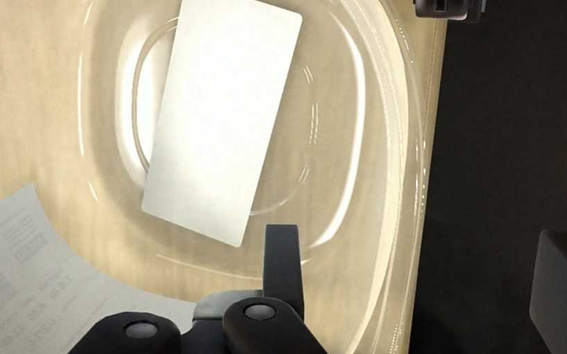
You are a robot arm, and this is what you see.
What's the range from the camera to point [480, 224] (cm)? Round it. 106
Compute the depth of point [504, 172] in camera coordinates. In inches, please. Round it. 41
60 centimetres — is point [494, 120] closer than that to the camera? No
